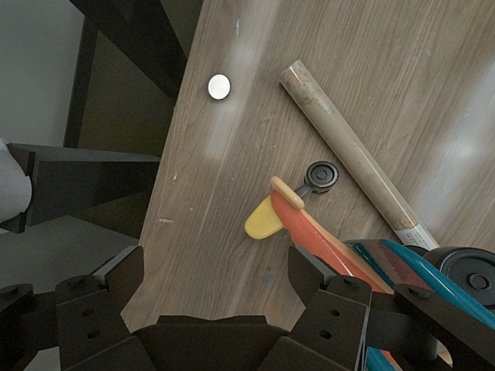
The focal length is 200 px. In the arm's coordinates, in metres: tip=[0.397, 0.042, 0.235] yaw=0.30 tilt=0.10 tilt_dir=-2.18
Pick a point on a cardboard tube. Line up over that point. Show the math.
Cardboard tube: at (333, 137)
Where the gripper would land: (228, 194)
Gap right in the picture ~ 0.163 m
Gap up in the picture ~ 0.096 m
Picture right, in the arm's axes = (cos(yaw), sin(yaw)) = (cos(0.30), sin(0.30)) = (0.955, 0.296)
Picture up, in the arm's axes = (-sin(yaw), cos(yaw)) = (-0.296, 0.955)
Move = gap right * picture right + gap up * picture up = 0.163 * (0.955, 0.296) + 0.096 * (-0.296, 0.955) = (0.127, 0.140) m
New position = tip + move = (0.397, 0.042) + (0.127, 0.140) = (0.524, 0.182) m
Distance to move = sqrt(0.127**2 + 0.140**2) = 0.189 m
Lined up before the move (within 0.02 m)? 0.189 >= 0.02, so no
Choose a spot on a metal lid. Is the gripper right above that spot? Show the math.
Metal lid: at (220, 83)
Where the gripper would land: (228, 194)
Gap right in the picture ~ -0.014 m
Gap up in the picture ~ 0.187 m
Picture right, in the arm's axes = (cos(yaw), sin(yaw)) = (cos(0.30), sin(0.30)) = (0.955, 0.296)
Picture up, in the arm's axes = (-sin(yaw), cos(yaw)) = (-0.296, 0.955)
Move = gap right * picture right + gap up * picture up = -0.014 * (0.955, 0.296) + 0.187 * (-0.296, 0.955) = (-0.069, 0.174) m
New position = tip + move = (0.397, 0.042) + (-0.069, 0.174) = (0.328, 0.216) m
Distance to move = sqrt((-0.069)**2 + 0.174**2) = 0.187 m
Lined up (within 0.02 m)? 0.187 >= 0.02, so no
